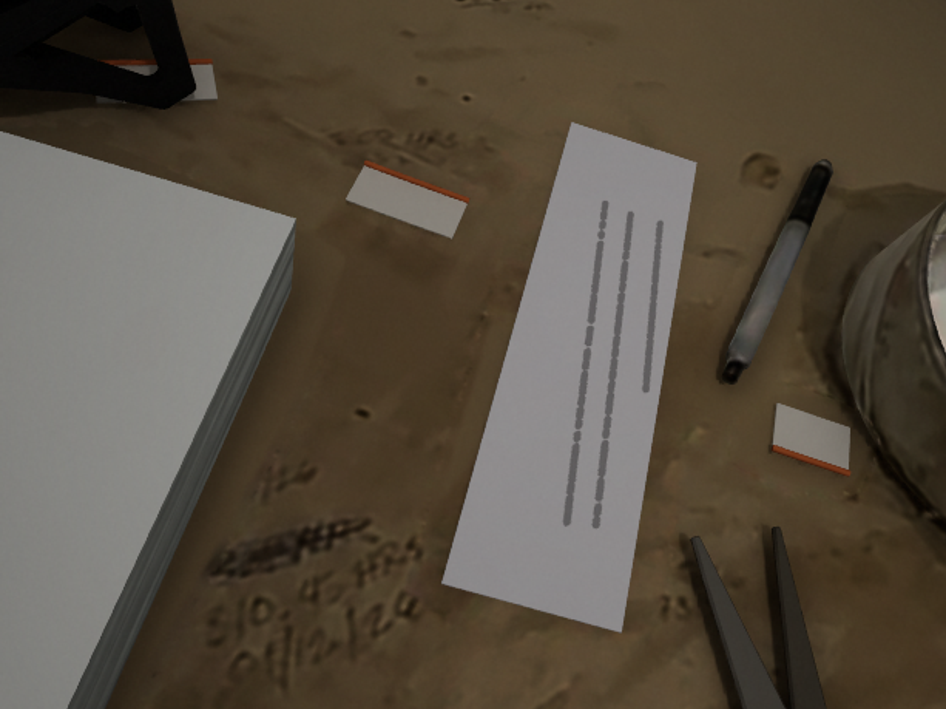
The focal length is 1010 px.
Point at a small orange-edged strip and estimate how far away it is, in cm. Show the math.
Position in the image: (369, 190)
Edges: (356, 180), (461, 219)
Apparent span = √((461 − 356)² + (219 − 180)²) = 112 px
Actual span ≈ 4.0 cm
Depth = focal length × actual span / apparent span = 1010 × 4.0 / 112 = 36.1 cm
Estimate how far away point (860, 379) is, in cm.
35.7
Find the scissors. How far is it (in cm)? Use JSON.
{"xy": [747, 664], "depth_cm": 28.6}
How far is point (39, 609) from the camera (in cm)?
22.0
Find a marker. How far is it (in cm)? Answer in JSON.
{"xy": [777, 278], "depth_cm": 37.9}
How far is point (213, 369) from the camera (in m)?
0.27
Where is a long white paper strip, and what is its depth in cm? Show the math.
Position in the image: (567, 346)
Edges: (506, 353), (660, 395)
Apparent span = √((660 − 506)² + (395 − 353)²) = 160 px
Actual span ≈ 5.4 cm
Depth = focal length × actual span / apparent span = 1010 × 5.4 / 160 = 34.1 cm
